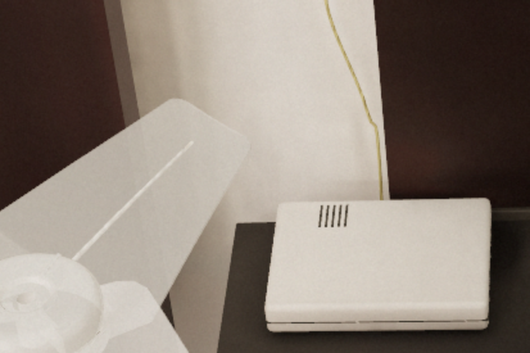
Q: Width across the white box, please. Use a full sentence.
A: To fit around the white box, the fingers should spread 0.17 meters.
Q: distance from camera to the translucent white fan blade? Use a full sentence.
A: From the lens, the translucent white fan blade is about 1.25 meters away.
Q: What distance separates the white box from the camera? Use a full sentence.
A: Along the camera's viewing axis, the white box is 1.82 meters out.
Q: How far is it from the translucent white fan blade seen at (128, 213) over to the white box seen at (438, 259)? Use a full sentence.
A: The distance separating the translucent white fan blade seen at (128, 213) and the white box seen at (438, 259) is roughly 0.62 meters.
